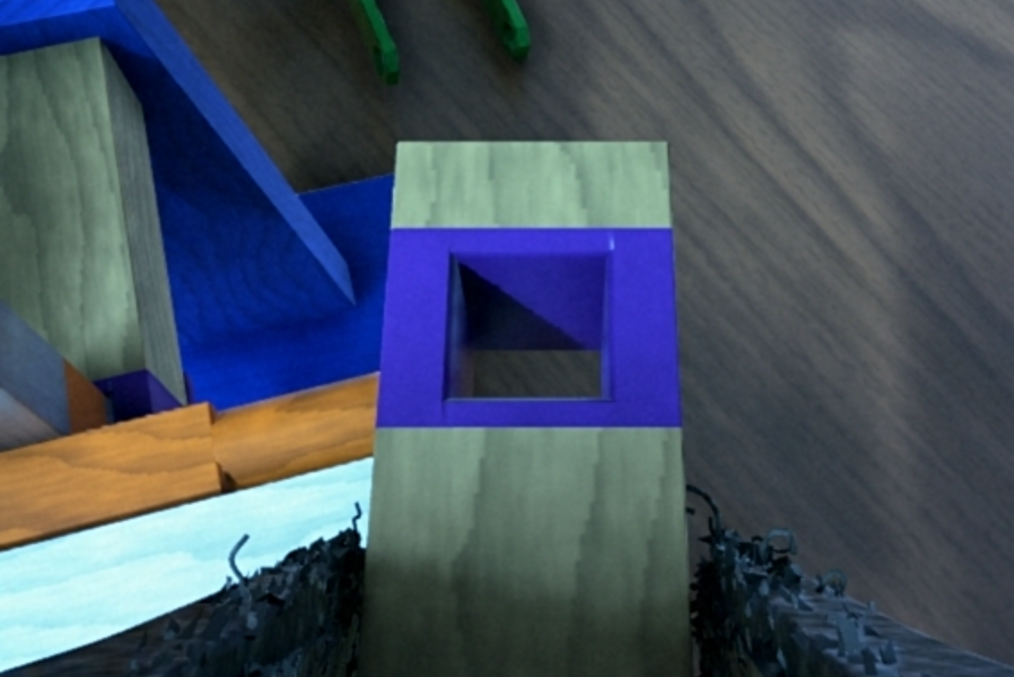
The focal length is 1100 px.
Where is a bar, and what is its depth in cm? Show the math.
Pixel: (494, 553)
Edge pixels: (376, 418), (681, 418)
Size in pixels = 681 - 376 = 305 px
Actual size: about 2.4 cm
Depth = focal length * actual size / size in pixels = 1100 * 2.4 / 305 = 8.7 cm
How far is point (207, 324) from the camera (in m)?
0.282
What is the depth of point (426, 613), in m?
0.080
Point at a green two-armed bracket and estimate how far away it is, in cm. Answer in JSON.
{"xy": [383, 56], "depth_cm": 31.6}
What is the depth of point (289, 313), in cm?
28.9
